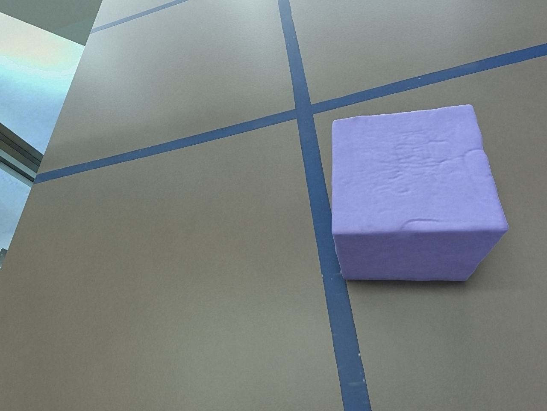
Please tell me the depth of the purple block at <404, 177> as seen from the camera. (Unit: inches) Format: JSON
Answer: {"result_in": 5.1}
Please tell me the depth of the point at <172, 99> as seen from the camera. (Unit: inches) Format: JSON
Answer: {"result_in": 11.8}
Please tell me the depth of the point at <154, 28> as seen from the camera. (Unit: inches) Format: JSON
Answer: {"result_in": 14.9}
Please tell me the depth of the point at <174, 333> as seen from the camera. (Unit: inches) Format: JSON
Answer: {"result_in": 7.3}
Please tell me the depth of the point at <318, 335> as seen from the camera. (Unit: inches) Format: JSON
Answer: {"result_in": 6.5}
